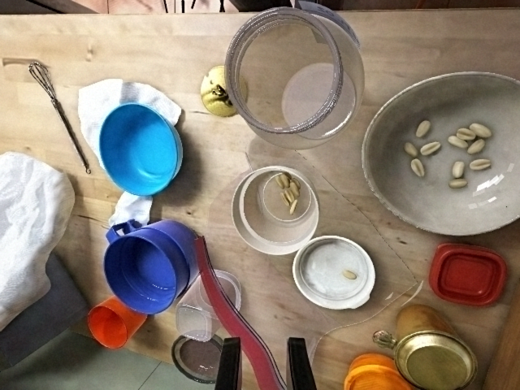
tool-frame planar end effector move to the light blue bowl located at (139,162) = 172 millimetres to the left / 54 millimetres up
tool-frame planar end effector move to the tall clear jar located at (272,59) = 9 millimetres to the right / 153 millimetres up
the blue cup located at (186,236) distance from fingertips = 287 millimetres
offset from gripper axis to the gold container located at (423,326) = 168 millimetres to the right / 103 millimetres down
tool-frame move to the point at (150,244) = 153 millimetres to the left / 57 millimetres down / 273 millimetres forward
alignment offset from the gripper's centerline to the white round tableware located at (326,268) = 82 millimetres to the right / 73 millimetres down
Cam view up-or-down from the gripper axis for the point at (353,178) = up
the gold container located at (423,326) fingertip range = 255 millimetres
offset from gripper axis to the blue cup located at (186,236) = 101 millimetres to the left / 42 millimetres down
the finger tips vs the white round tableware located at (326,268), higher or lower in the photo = lower
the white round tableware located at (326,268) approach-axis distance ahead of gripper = 233 millimetres
